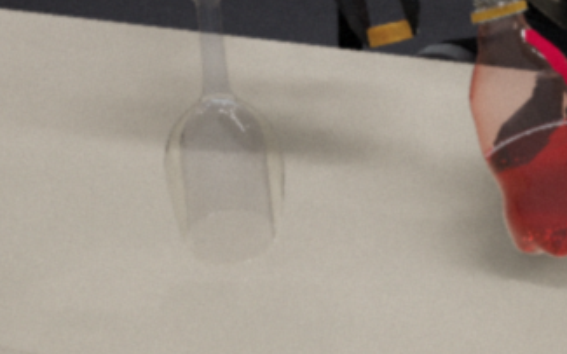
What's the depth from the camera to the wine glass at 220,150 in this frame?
50.0 cm

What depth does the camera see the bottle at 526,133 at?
48.6 cm

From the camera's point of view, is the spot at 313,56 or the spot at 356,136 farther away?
The spot at 313,56

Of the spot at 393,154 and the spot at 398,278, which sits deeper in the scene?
The spot at 393,154

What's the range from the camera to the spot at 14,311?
52.1 cm

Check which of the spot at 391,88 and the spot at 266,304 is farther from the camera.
The spot at 391,88

